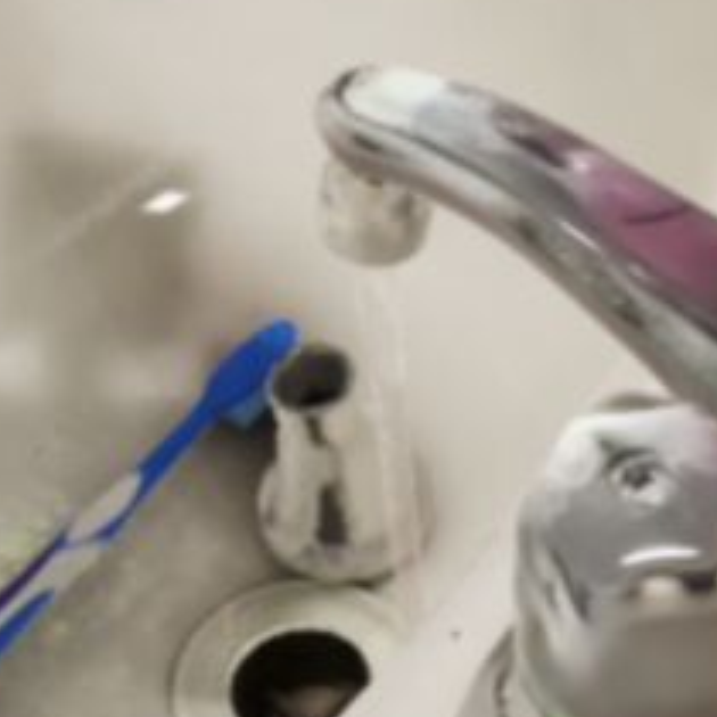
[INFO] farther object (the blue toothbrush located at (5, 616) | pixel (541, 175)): blue toothbrush located at (5, 616)
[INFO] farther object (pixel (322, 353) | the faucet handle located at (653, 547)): pixel (322, 353)
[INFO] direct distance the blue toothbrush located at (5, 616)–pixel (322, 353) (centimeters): 10
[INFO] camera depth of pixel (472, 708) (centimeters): 49
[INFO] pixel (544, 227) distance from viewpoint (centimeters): 50
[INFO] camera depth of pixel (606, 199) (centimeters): 50
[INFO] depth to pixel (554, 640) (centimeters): 47
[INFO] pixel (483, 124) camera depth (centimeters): 51
